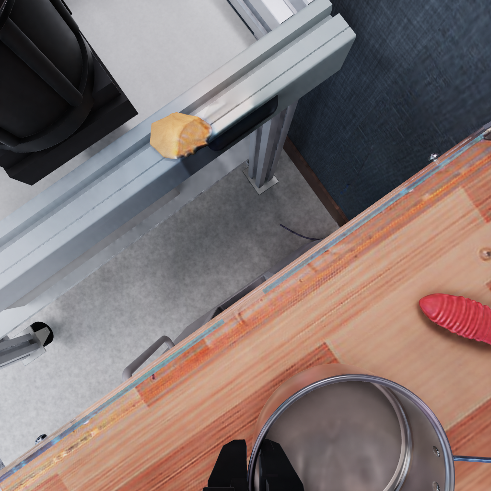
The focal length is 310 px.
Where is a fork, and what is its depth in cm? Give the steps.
Location: (461, 314)
Edge pixels: (451, 332), (462, 296)
Span in pixels = sqrt((462 - 451)^2 + (332 - 296)^2) = 38 px
Real span ≈ 2.3 cm
Depth = focal length * real span / span in pixels = 310 * 2.3 / 38 = 18.8 cm
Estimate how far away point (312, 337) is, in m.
0.198
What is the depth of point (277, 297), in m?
0.199
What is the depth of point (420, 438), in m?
0.160
